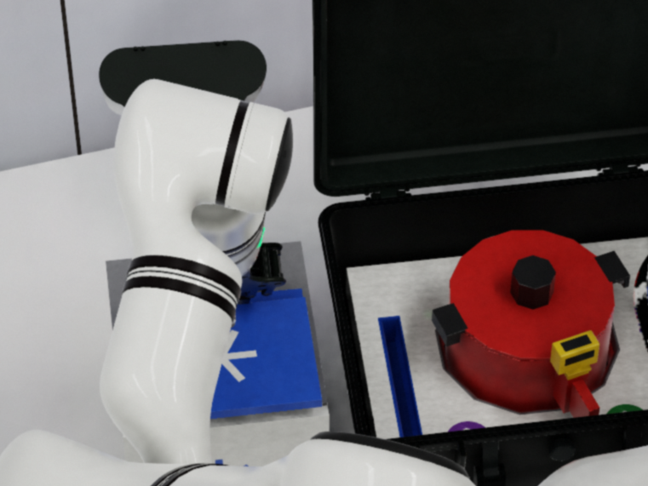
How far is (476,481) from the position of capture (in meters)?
1.693

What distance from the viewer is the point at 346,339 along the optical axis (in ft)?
5.643

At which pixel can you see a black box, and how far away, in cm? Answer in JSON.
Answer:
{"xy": [502, 55], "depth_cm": 175.5}

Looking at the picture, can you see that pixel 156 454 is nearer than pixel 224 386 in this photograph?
Yes

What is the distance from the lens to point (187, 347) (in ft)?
4.105

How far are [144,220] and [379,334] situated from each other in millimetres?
537

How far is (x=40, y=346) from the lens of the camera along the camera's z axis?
184.2 cm

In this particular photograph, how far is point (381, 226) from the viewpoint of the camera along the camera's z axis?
1.813 m

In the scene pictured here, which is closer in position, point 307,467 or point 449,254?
point 307,467

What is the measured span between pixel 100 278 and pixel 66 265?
0.094 feet

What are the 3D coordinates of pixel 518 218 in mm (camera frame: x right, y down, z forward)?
(141, -18, 1826)

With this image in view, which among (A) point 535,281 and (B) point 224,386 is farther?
(A) point 535,281

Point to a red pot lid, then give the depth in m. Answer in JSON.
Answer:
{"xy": [547, 294], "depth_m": 1.733}

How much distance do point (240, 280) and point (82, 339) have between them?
0.580 metres

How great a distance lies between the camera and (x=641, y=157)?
1.821m

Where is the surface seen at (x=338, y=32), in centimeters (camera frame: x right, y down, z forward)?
(1.0, -14.4, 171.6)

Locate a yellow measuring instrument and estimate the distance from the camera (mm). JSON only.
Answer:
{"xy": [586, 354], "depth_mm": 1697}

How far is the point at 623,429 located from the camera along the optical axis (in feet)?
5.557

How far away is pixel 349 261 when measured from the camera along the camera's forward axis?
6.023 ft

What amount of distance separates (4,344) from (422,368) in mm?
312
